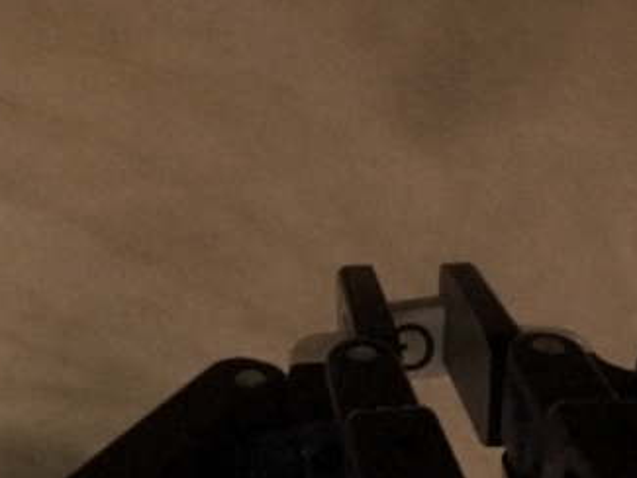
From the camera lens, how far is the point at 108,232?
21.0cm

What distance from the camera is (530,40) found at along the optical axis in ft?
0.66

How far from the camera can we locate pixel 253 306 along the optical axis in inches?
8.68

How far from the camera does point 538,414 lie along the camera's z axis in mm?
114

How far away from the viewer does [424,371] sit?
174mm
